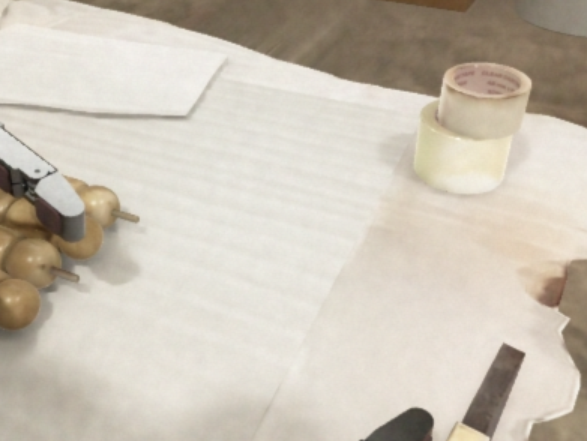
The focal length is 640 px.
With the clear tape roll at (x=479, y=95) set to zero depth, the white foam sheet at (x=74, y=65) sits at 0.33 meters.
Measured point to point, the white foam sheet at (x=74, y=65) and the surface at (x=56, y=383) are 0.64 meters apart.
In this image, the depth of the surface at (x=482, y=168) is roughly 0.73 meters.
The surface at (x=479, y=110) lies at roughly 0.69 meters from the camera.
The vector from the surface at (x=482, y=168) to the surface at (x=479, y=110) has a length of 0.07 meters.
The surface at (x=206, y=197) sits 0.74 meters from the camera.
